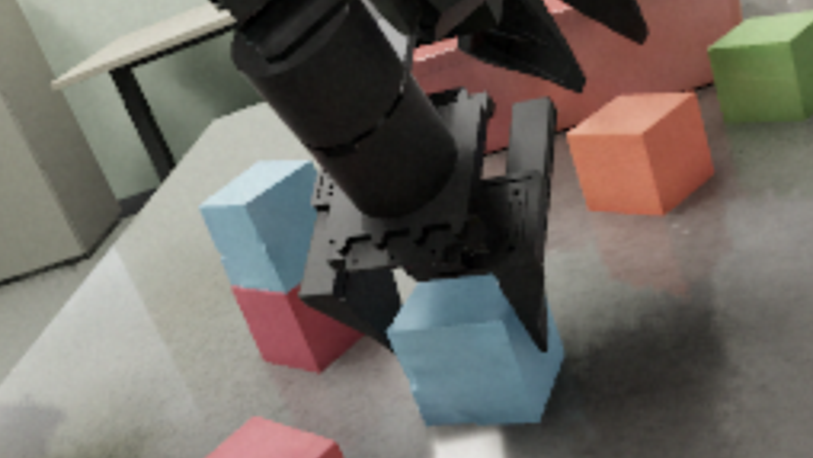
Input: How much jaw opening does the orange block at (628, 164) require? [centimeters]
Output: 8.5
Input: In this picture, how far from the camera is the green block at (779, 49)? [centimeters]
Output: 63.0
